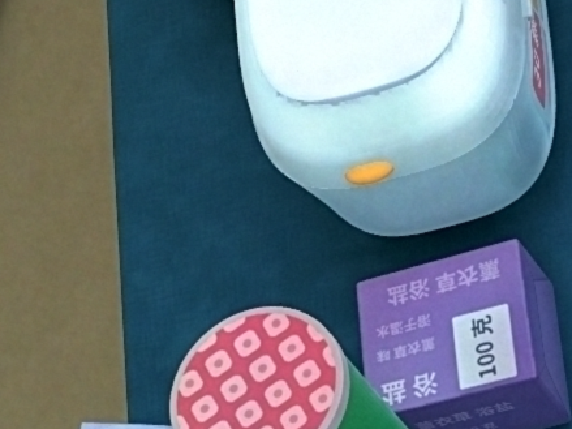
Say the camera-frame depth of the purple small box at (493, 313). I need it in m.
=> Approx. 2.19 metres
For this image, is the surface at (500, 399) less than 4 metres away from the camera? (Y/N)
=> Y
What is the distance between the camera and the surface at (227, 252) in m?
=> Approx. 2.31 metres
